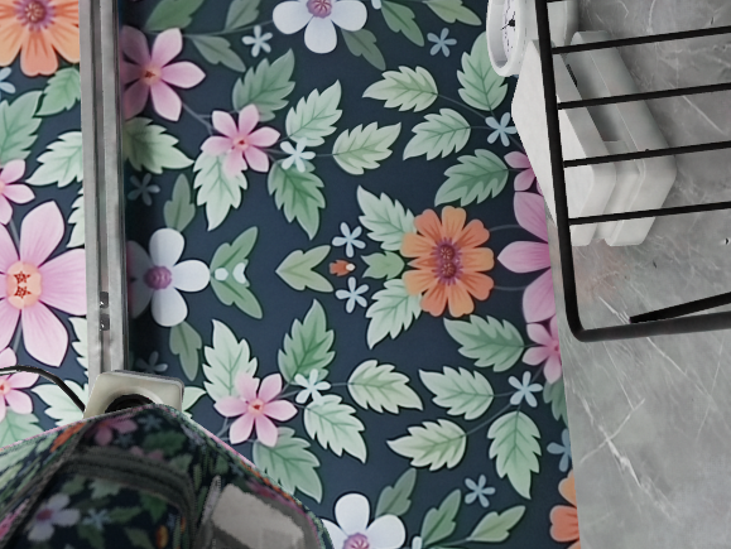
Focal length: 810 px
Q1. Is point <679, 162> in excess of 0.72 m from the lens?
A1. no

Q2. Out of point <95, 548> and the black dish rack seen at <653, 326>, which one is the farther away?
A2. the black dish rack seen at <653, 326>

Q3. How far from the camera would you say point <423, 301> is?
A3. about 76.4 cm

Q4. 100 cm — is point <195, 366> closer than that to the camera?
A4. yes

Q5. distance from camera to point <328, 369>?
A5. about 74.8 cm

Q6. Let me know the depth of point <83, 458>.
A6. about 10.7 cm

